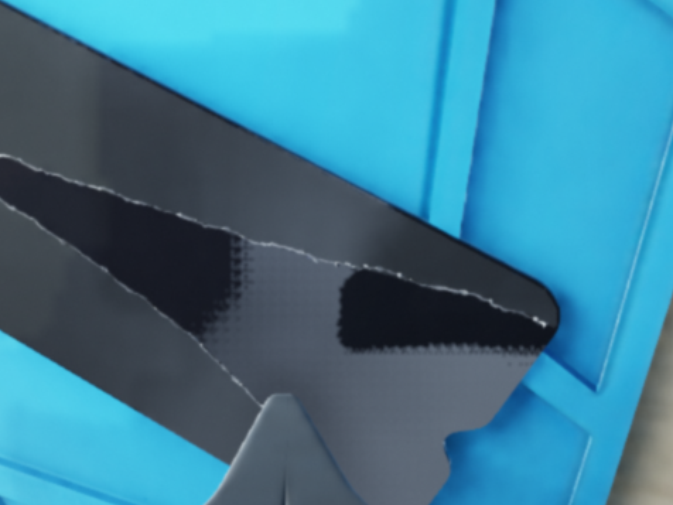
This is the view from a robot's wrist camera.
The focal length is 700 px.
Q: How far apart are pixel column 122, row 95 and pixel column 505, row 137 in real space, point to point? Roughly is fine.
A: 0.06 m
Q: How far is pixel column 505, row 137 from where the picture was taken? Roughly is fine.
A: 0.10 m
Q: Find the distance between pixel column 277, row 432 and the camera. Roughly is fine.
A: 0.09 m
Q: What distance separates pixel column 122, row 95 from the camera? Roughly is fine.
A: 0.12 m
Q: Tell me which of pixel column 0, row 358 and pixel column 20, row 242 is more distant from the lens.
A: pixel column 0, row 358
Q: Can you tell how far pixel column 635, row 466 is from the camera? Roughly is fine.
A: 0.12 m
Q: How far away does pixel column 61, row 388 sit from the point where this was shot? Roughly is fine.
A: 0.16 m
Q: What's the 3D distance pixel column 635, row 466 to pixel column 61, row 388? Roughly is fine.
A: 0.12 m
